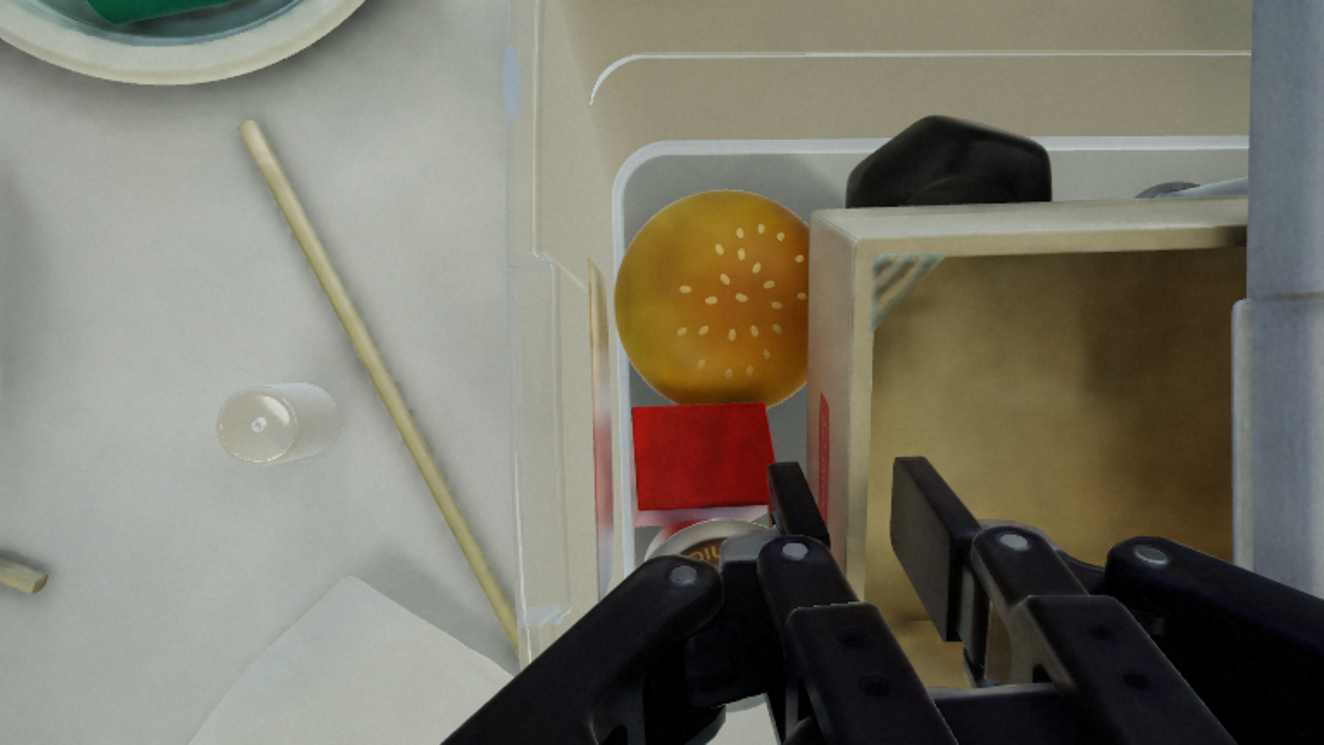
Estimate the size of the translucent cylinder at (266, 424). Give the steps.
True size: about 3.7 cm
Edge pixels: (215, 427), (339, 422)
Size in pixels = sqrt((339 - 215)^2 + (427 - 422)^2) = 124 px
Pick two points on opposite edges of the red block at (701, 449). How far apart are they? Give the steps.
True size: about 3.3 cm
Edge pixels: (700, 405), (704, 518)
Size in pixels = sqrt((704 - 700)^2 + (518 - 405)^2) = 113 px
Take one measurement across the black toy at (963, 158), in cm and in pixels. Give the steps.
True size: about 5.0 cm
Edge pixels: (858, 162), (1049, 156)
Size in pixels = sqrt((1049 - 858)^2 + (162 - 156)^2) = 191 px
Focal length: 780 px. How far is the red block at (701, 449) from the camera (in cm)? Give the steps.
Distance = focal length * true size / size in pixels = 780 * 3.3 / 113 = 22.8 cm
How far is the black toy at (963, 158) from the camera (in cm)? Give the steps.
Distance = focal length * true size / size in pixels = 780 * 5.0 / 191 = 20.4 cm
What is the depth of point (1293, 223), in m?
0.132
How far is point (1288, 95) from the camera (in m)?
0.132
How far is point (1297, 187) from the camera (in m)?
0.131
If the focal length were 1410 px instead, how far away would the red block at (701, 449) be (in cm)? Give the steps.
Distance = focal length * true size / size in pixels = 1410 * 3.3 / 113 = 41.2 cm
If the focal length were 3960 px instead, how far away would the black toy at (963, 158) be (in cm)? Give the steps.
Distance = focal length * true size / size in pixels = 3960 * 5.0 / 191 = 103.7 cm
